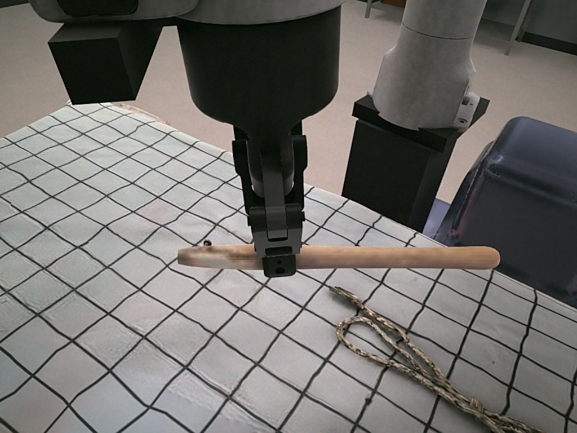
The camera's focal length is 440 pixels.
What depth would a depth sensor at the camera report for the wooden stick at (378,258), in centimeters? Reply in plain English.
About 31.2 cm from the camera.
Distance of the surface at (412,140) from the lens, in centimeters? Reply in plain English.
I'd estimate 72.4 cm.
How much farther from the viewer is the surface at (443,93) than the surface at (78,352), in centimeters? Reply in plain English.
The gap is 29.9 cm.
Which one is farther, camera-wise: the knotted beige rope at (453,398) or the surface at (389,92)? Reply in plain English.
the surface at (389,92)
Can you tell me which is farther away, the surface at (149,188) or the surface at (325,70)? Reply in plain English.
The surface at (149,188) is more distant.
